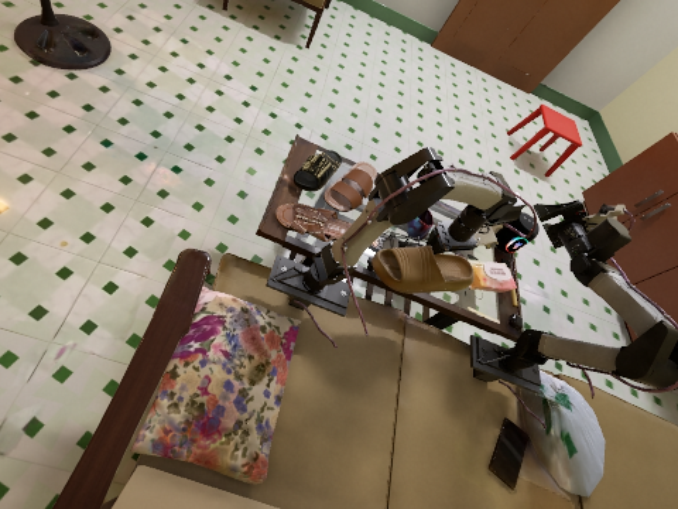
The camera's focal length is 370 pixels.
Q1. For this photo, is the black slide sandal at column 312, row 173 or the floral cushion at column 201, row 398 closer to the camera?
A1. the floral cushion

Q2. camera to the brown slide sandal at column 351, row 181 distance pls
[inches]
A2. 50 in

Q3. Depth reading at the white plastic bag at column 577, row 426 (inches)?
A3. 43 in

Q4. The floral cushion at column 201, row 398 from the tan slide at column 449, row 270, distance (inches)?
A4. 28 in

Q5. What's the depth of the brown leather sandal at column 293, row 219 in this frame (inches)?
A5. 43 in

Q6. What's the camera depth reading for the tan slide at column 449, row 270 (inches)?
A6. 42 in

Q7. Work out how far the black smartphone at column 509, row 443 is from the camera's viewpoint. [inches]
A7. 44 in

Q8. Please report the distance between the lens and the point at column 6, row 102. [inches]
A8. 53 in

